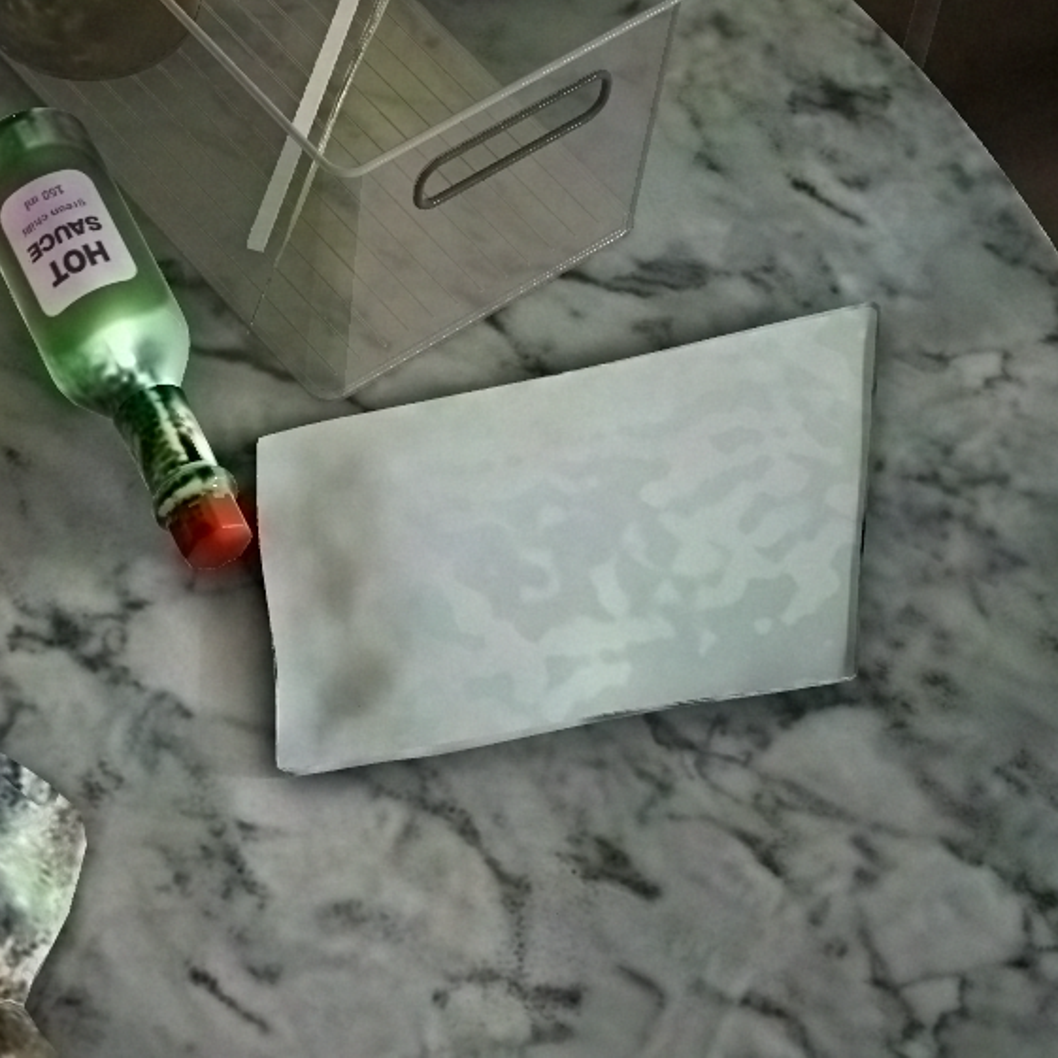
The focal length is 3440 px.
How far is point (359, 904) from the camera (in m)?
1.052
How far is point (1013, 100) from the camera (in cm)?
225.8
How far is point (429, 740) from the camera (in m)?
1.071
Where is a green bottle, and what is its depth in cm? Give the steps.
Location: (91, 346)
Edges: (38, 349), (167, 284)
Size in pixels = √((167 - 38)² + (349 - 284)²) = 144 px
Real size ≈ 4.8 cm
Depth = focal length × real size / size in pixels = 3440 × 4.8 / 144 = 114.7 cm
